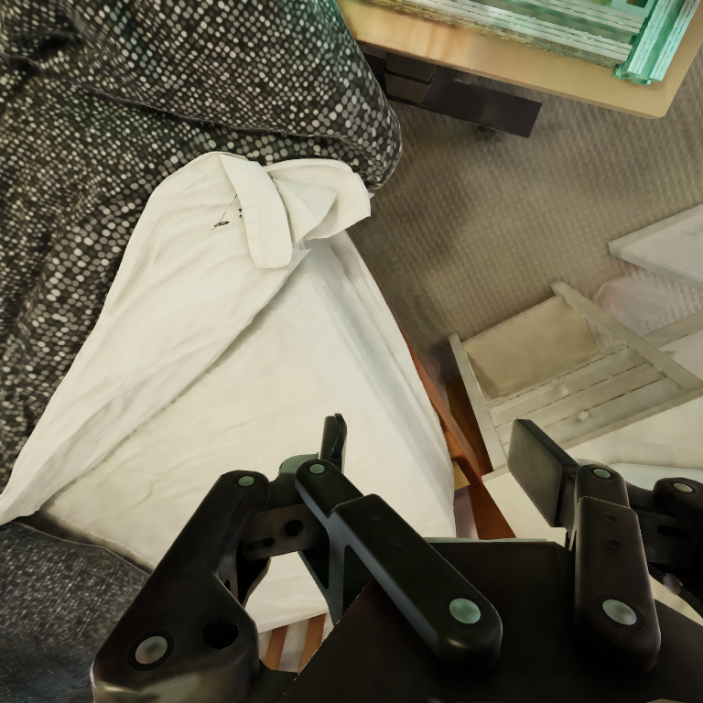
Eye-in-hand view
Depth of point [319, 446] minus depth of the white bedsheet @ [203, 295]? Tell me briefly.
0.136 m, approximately.
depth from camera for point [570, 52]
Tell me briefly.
It's roughly 0.447 m from the lens.
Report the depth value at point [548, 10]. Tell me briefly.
Roughly 0.417 m from the viewpoint.
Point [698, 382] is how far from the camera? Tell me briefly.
Estimated at 0.688 m.
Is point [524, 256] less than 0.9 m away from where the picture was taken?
No
